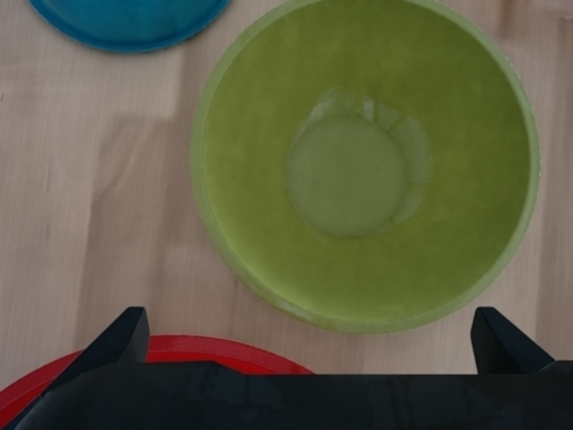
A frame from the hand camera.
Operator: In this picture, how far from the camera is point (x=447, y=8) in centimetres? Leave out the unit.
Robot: 31.7
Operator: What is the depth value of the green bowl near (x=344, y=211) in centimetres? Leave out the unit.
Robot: 38.3
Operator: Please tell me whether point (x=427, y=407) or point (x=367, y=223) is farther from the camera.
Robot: point (x=367, y=223)
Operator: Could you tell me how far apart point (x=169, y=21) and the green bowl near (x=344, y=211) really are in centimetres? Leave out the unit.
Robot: 16.5
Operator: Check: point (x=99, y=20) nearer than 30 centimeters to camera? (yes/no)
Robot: no
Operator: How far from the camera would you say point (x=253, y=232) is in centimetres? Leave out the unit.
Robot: 34.8
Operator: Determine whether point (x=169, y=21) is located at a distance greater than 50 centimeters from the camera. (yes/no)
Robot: no
